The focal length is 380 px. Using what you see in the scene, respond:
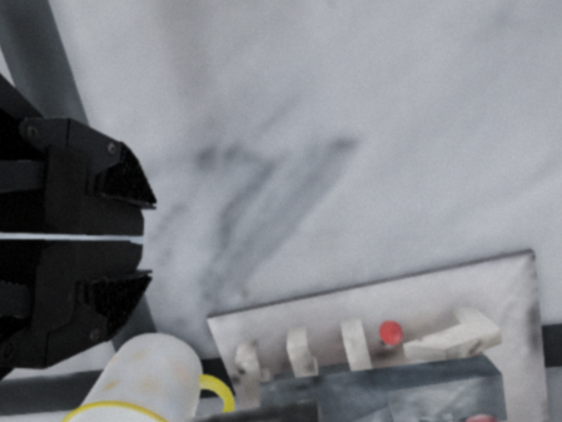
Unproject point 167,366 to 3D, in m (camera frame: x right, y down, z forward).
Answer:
(-0.096, 0.129, 0.331)

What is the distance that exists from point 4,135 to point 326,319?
29.3 centimetres

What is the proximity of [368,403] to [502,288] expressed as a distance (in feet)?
0.488

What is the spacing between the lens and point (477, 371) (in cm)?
28.2

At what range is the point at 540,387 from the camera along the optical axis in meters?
0.364

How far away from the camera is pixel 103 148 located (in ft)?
0.464

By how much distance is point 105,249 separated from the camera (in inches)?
5.91

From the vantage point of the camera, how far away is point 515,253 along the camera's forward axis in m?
0.316

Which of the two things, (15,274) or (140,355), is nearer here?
(15,274)

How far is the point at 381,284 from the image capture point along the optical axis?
0.330m

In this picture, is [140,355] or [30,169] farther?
[140,355]

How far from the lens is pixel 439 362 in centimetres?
29.8

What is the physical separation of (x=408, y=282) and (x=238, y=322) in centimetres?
15.3

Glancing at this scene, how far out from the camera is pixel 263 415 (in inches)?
9.36

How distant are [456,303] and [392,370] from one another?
8.3 cm

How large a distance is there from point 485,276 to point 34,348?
12.54 inches

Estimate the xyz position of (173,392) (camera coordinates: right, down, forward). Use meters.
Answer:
(-0.086, 0.144, 0.316)

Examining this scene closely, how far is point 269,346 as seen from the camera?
36.1cm

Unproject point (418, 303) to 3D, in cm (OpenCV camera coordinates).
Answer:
(11.8, 7.8, 33.5)

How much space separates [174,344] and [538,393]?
1.107 feet
